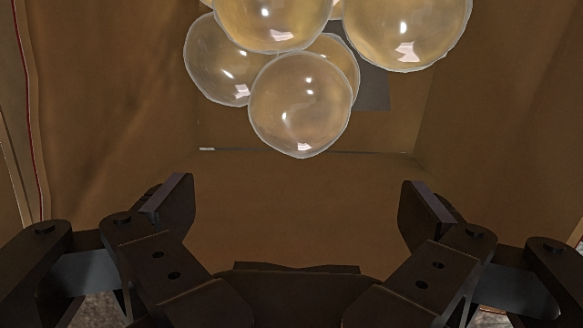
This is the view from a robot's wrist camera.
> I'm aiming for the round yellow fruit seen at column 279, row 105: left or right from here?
left
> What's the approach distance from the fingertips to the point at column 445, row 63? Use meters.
approximately 0.236 m
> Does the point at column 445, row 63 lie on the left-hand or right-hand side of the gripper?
right
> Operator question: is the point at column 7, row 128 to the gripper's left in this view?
yes
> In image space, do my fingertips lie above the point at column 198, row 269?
yes
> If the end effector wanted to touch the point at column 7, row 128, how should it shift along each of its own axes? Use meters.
left by 0.148 m / up by 0.019 m / forward by 0.033 m
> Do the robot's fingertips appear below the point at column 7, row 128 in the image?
yes
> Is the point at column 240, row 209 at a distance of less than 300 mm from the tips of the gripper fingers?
yes
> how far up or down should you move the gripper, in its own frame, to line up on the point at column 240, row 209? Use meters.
down by 0.062 m
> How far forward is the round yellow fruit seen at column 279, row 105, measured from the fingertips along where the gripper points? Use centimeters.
approximately 9.7 cm
